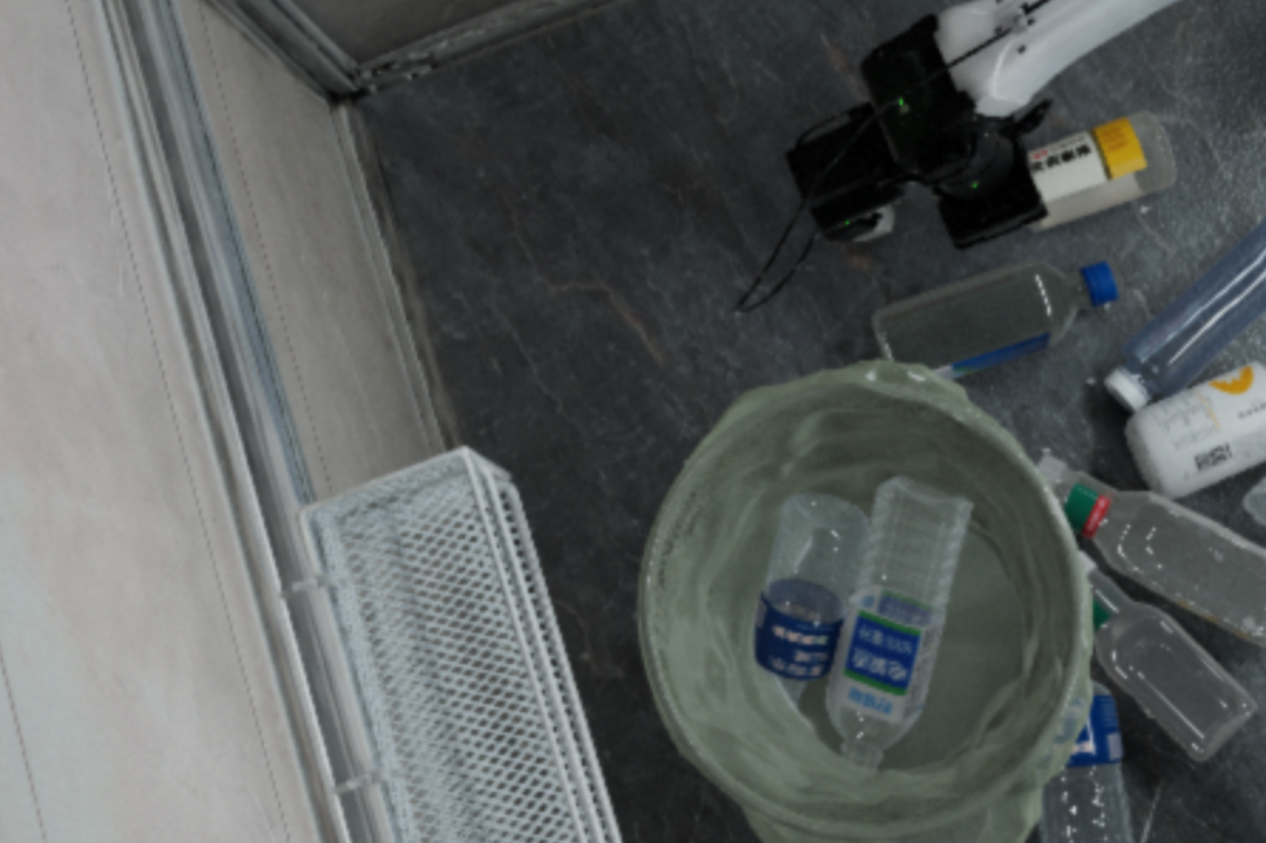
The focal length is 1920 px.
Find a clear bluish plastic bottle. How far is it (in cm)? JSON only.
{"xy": [1193, 327], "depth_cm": 138.1}
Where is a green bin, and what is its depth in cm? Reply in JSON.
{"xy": [975, 693], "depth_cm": 138.8}
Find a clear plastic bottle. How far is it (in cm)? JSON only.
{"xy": [799, 645], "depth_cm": 133.8}
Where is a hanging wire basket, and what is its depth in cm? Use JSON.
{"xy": [444, 486], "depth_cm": 109.5}
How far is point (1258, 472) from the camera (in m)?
1.403
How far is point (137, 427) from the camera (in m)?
0.955
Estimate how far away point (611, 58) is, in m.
1.543
